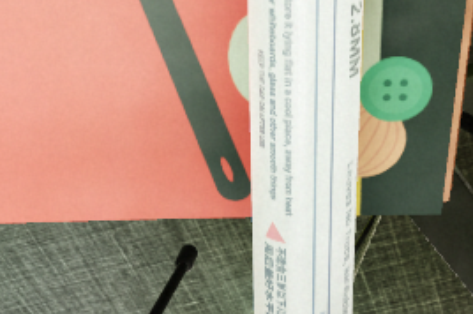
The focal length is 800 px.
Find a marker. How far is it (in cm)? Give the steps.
Position in the image: (300, 163)
Edge pixels: (251, 144), (357, 144)
Size in the image = 357 - 251 = 106 px
True size ≈ 1.5 cm
Depth = focal length * true size / size in the image = 800 * 1.5 / 106 = 11.3 cm
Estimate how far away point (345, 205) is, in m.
0.118
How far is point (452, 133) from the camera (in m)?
0.149
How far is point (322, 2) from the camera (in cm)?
10.0
